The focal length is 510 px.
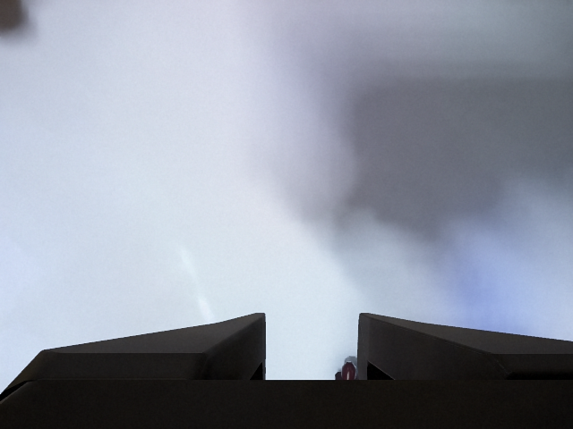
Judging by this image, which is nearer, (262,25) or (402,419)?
(402,419)

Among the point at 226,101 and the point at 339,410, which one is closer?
the point at 339,410

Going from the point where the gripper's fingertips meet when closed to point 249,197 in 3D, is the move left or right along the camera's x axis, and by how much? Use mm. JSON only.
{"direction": "left", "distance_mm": 19}

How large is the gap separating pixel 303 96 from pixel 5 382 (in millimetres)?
154

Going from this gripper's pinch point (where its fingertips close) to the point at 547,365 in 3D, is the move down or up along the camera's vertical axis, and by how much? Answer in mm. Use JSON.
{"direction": "up", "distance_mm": 16}

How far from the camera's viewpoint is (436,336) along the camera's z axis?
0.228ft

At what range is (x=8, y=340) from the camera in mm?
191

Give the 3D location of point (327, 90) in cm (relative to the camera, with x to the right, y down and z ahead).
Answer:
(1.3, -4.0, 16.7)

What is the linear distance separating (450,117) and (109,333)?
0.143 m

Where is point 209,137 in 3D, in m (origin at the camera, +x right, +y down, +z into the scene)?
(-0.025, -0.026, 0.171)

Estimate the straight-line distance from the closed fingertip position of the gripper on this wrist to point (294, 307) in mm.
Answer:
58

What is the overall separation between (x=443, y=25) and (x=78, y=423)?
0.156 meters

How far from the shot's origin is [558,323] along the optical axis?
7.29 inches

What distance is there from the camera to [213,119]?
0.170 metres

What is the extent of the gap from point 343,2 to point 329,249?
81mm

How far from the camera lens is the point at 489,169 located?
0.565ft

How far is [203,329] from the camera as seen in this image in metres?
0.080

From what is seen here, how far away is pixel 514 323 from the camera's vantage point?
186 millimetres

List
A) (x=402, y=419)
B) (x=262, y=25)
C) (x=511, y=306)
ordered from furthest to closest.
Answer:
(x=511, y=306) > (x=262, y=25) > (x=402, y=419)

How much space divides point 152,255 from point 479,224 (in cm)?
11.4

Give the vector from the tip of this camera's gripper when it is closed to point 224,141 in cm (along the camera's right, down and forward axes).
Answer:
(-2.7, -5.5, 4.3)

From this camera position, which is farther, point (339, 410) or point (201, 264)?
point (201, 264)

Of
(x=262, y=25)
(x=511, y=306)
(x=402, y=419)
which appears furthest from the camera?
(x=511, y=306)

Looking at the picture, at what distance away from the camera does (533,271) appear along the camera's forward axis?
0.593 feet

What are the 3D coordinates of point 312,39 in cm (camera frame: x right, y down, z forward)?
(0.8, -5.6, 16.3)

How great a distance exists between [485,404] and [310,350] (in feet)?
0.486

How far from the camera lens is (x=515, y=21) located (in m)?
0.161
